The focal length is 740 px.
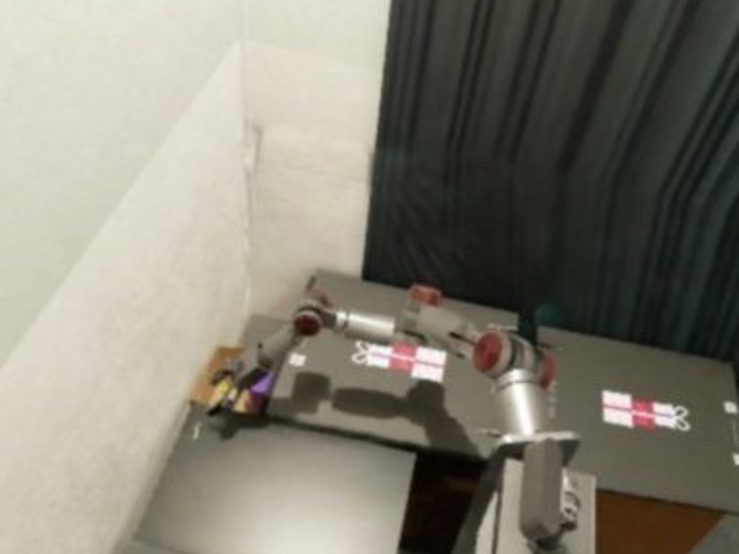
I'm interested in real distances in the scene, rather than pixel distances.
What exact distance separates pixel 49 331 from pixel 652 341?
1625 mm

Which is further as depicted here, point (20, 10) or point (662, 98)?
point (662, 98)

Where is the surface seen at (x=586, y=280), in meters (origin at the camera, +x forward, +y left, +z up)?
(2.022, -0.613, -0.012)

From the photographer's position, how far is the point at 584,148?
1.75 metres

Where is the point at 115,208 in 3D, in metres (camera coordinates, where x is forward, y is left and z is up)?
(1.344, 0.423, 0.112)

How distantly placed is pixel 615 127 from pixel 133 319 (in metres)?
1.12

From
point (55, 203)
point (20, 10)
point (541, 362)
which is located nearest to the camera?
point (20, 10)

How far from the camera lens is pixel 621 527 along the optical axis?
6.769 feet

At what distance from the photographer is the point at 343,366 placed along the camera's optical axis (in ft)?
6.50

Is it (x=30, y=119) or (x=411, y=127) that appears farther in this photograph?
(x=411, y=127)

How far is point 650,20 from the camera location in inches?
59.18

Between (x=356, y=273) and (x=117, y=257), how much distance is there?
0.93 metres

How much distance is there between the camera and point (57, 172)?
113.8 cm

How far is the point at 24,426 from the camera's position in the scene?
46.86 inches

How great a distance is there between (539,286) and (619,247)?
0.855 feet

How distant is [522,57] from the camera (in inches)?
63.98

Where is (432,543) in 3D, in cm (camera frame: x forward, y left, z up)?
(235.4, -21.1, -86.6)

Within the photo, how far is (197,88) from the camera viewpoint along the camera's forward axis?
5.240ft

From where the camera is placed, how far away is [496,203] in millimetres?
1912

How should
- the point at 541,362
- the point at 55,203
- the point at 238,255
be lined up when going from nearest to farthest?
the point at 55,203 → the point at 541,362 → the point at 238,255

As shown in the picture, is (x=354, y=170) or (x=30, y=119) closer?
(x=30, y=119)

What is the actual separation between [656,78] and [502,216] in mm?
530

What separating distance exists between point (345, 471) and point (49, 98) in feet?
3.52
